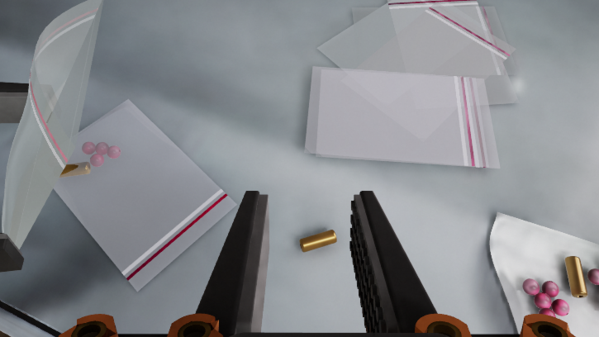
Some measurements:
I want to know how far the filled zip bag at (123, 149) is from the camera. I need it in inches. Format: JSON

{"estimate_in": 11.6}

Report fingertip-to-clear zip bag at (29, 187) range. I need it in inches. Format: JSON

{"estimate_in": 4.0}

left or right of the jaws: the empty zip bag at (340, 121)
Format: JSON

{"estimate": "right"}

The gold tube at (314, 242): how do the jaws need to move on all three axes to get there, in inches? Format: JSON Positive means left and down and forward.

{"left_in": -0.2, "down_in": 2.3, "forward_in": 3.4}

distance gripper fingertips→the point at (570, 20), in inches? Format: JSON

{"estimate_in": 12.0}

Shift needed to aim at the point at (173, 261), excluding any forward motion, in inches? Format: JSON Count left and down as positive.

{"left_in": 2.7, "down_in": 2.7}

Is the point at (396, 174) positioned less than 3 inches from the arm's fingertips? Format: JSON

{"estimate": false}

